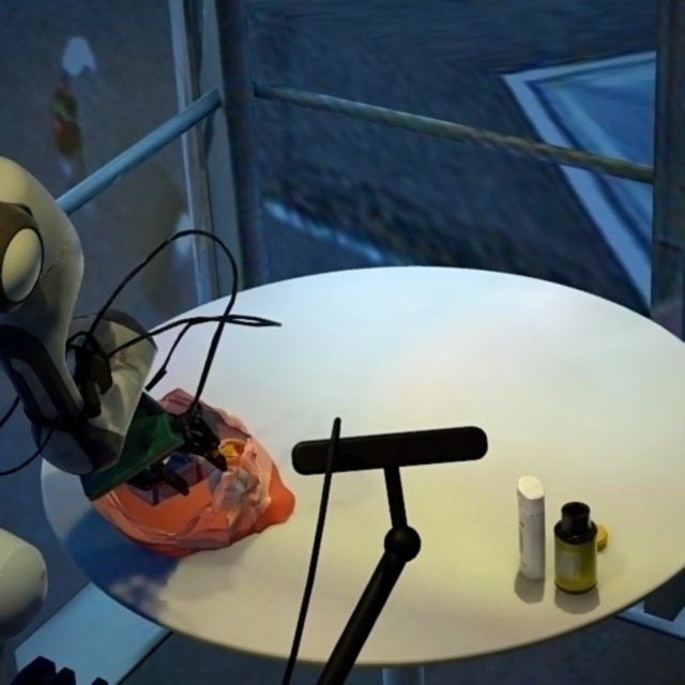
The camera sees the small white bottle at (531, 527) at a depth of 258 centimeters.
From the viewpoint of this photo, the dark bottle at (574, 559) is 256 centimeters away.
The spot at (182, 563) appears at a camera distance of 269 centimeters.
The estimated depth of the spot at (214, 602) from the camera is 262 centimeters.
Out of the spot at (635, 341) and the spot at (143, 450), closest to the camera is the spot at (143, 450).
